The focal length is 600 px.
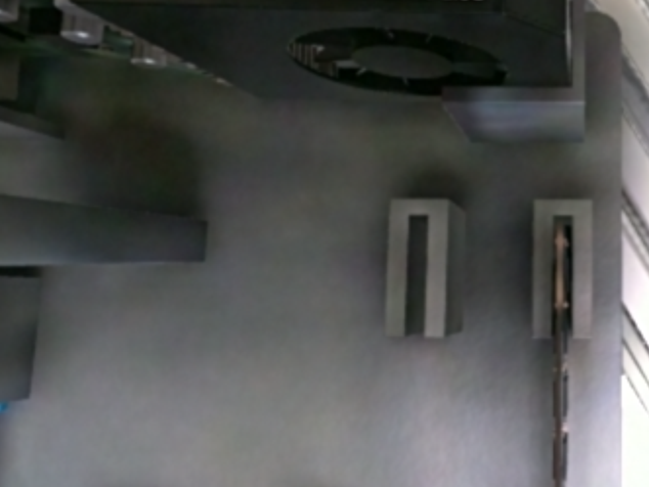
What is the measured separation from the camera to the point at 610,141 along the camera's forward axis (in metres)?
0.153

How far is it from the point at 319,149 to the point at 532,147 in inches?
2.42

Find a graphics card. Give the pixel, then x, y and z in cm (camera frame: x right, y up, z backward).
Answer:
(513, 36), at (3.3, 3.7, -10.2)

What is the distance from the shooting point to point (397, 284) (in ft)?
0.499

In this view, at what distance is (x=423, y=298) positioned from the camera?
16.6 cm

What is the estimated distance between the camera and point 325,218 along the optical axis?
0.185 m

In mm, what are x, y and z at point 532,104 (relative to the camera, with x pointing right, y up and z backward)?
(47, 32, -129)

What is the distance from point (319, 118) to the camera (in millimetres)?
189

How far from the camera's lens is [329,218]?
185 millimetres

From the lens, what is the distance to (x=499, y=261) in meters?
0.164

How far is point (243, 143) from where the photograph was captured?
0.197 metres

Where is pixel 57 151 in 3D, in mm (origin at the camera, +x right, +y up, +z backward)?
(-65, 27, -219)
